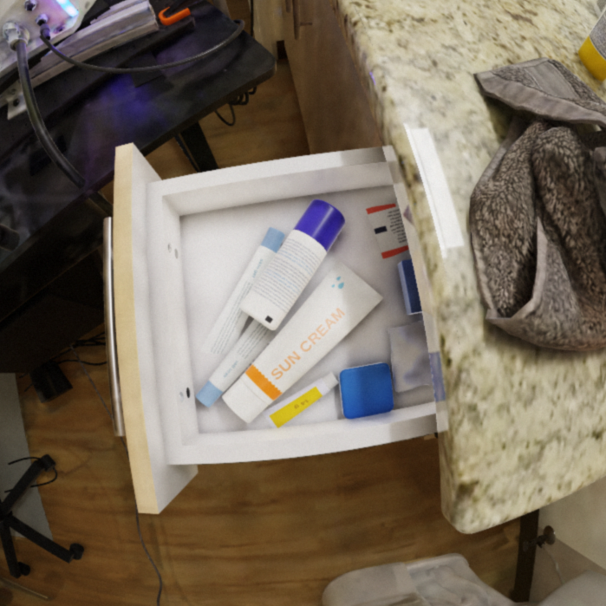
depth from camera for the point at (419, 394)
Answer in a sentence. From the viewpoint of this photo, the point at (419, 394) is 33.0 centimeters away.
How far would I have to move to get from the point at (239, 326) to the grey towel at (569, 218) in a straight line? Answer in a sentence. The direct distance between the point at (239, 326) and the grey towel at (569, 218) works out to 27.6 centimeters.
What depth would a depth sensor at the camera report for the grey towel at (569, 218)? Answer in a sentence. In camera coordinates, the grey towel at (569, 218) has a depth of 19.2 centimeters.
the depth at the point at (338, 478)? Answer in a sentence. The camera sees the point at (338, 478) at a depth of 98.9 centimeters.
